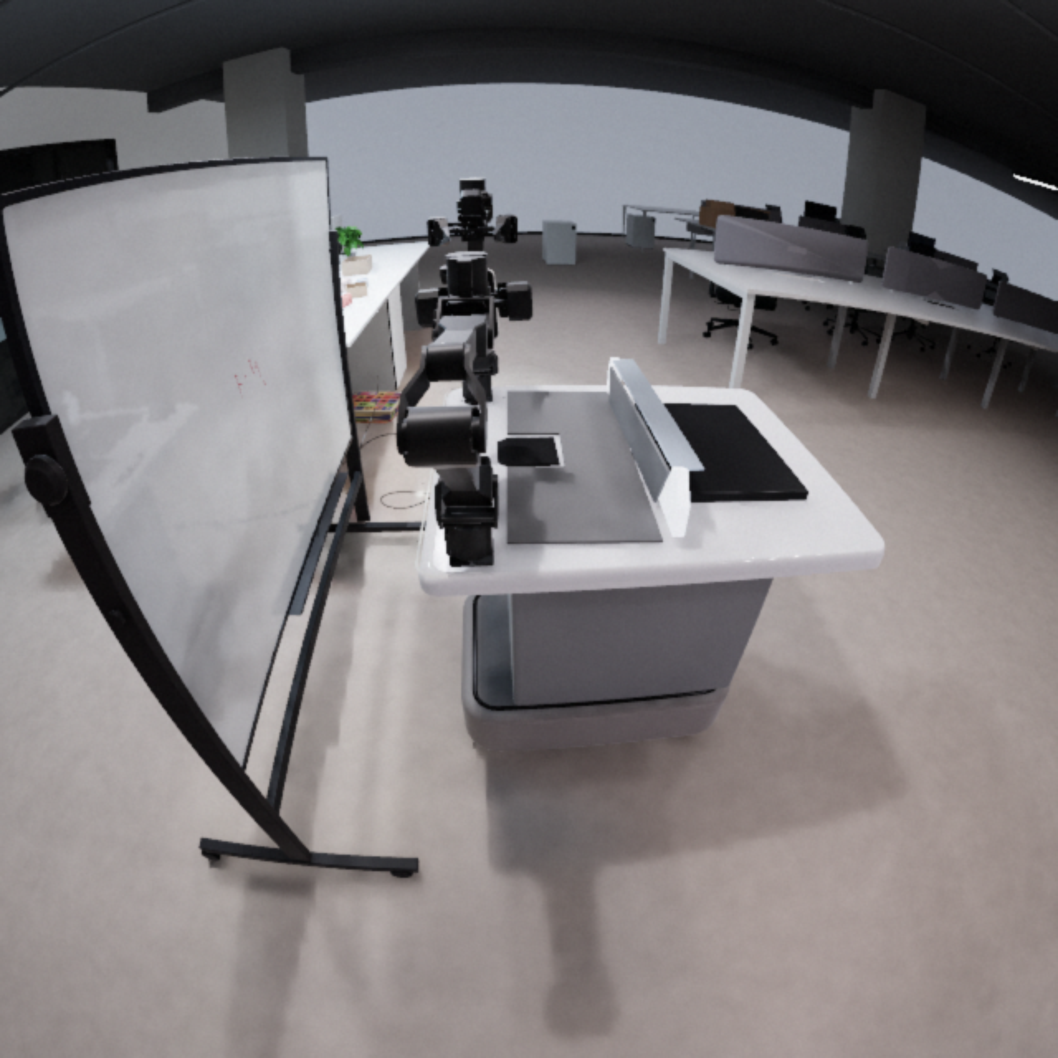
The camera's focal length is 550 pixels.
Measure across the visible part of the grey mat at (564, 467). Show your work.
True size ≈ 24.2 cm
Edges: (507, 467), (636, 467)
Size in the image = 636 - 507 = 129 px
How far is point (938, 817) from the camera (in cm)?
105.2
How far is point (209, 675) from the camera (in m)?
0.72
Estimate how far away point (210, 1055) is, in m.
0.62
